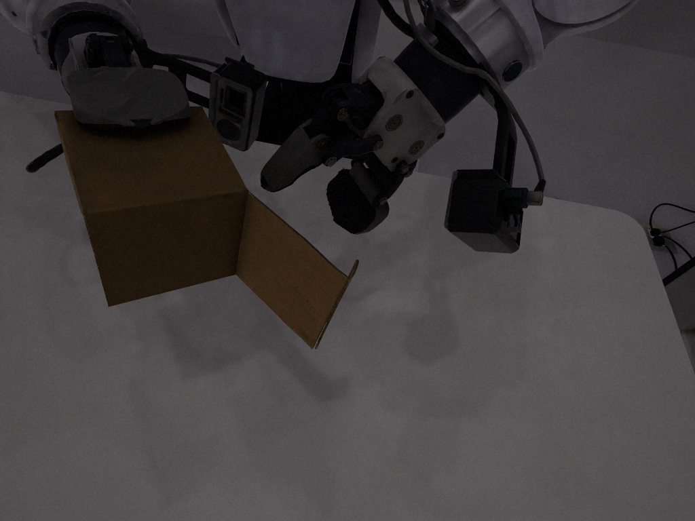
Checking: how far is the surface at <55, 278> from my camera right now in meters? 0.418 meters
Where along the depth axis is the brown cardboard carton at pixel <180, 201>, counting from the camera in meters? 0.213 meters
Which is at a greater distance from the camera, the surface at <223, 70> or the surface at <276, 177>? The surface at <223, 70>
